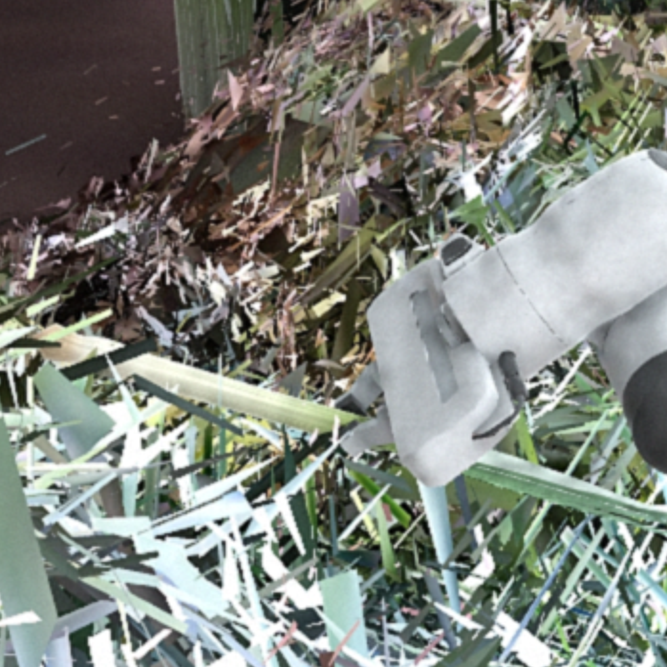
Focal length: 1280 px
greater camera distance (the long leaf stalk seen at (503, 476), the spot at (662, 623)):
the spot at (662, 623)
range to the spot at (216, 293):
1.5m
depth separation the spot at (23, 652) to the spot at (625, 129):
0.8m
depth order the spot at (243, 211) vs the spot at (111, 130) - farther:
the spot at (111, 130)
